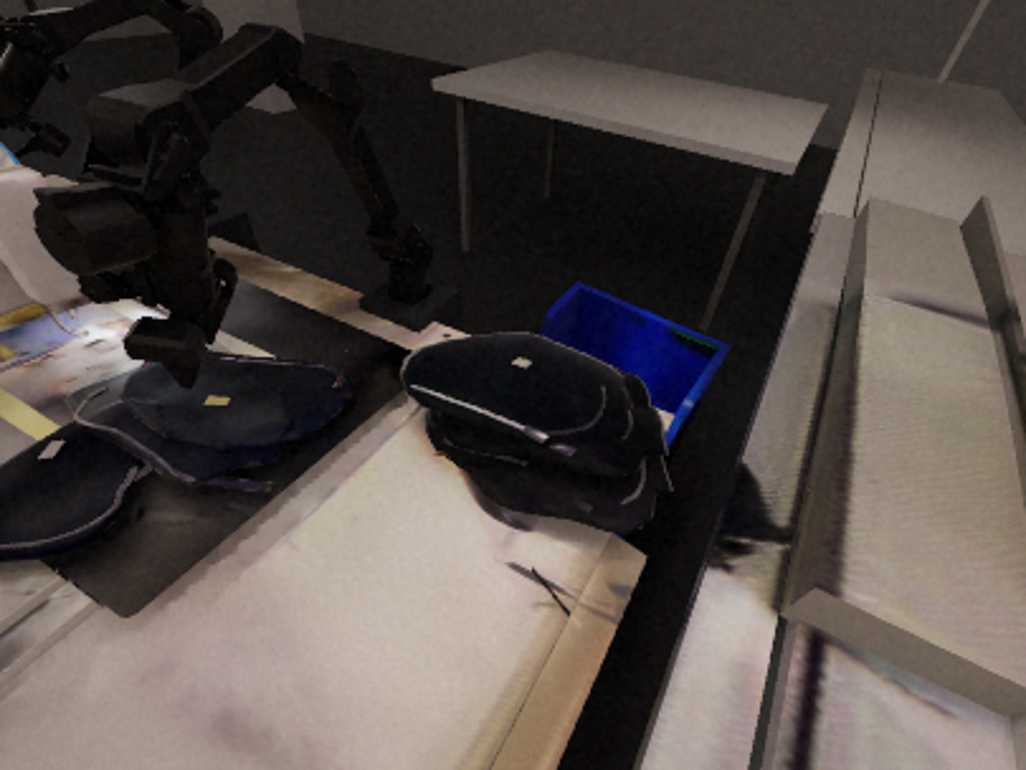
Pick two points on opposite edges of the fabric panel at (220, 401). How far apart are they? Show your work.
True size ≈ 29.8 cm
Opposite edges: (122, 391), (336, 413)
Size in the image = √((336 - 122)² + (413 - 391)²) = 215 px
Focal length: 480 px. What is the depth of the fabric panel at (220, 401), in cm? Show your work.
Depth = focal length × true size / size in the image = 480 × 29.8 / 215 = 66.5 cm
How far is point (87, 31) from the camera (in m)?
0.849
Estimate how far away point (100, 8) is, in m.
0.833
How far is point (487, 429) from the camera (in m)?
0.611
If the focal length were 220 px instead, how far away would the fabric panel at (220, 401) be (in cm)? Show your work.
Depth = focal length × true size / size in the image = 220 × 29.8 / 215 = 30.5 cm
